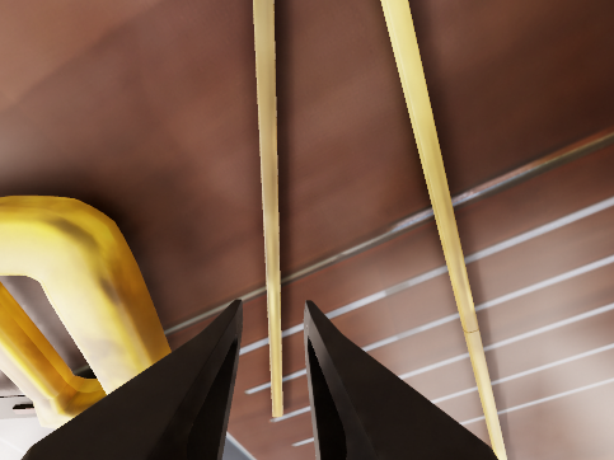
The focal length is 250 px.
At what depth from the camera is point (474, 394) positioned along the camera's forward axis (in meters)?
0.181

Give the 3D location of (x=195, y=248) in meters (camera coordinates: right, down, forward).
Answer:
(-0.056, 0.009, 0.118)

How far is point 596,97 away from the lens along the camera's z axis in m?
0.110

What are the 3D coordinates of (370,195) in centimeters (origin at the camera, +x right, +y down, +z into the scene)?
(2.7, -1.6, 11.6)

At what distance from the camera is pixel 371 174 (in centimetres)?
11.2

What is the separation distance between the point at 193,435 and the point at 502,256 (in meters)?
0.155

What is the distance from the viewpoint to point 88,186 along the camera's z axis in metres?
0.101

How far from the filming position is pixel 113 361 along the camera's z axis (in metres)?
0.109

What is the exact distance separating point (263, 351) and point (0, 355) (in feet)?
0.425

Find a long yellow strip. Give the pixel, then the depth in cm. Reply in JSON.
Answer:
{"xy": [491, 421], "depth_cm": 18.6}

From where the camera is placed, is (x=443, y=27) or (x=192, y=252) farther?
(x=192, y=252)

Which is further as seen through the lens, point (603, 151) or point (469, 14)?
point (603, 151)

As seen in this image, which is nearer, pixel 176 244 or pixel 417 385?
pixel 176 244

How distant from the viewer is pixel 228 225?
0.115 meters

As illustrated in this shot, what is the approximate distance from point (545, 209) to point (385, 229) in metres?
0.074

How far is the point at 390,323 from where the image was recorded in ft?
0.488

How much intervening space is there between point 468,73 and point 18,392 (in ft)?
0.992

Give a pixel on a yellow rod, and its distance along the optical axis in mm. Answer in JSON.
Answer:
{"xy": [265, 5], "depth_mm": 80}

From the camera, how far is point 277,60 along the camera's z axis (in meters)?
0.091
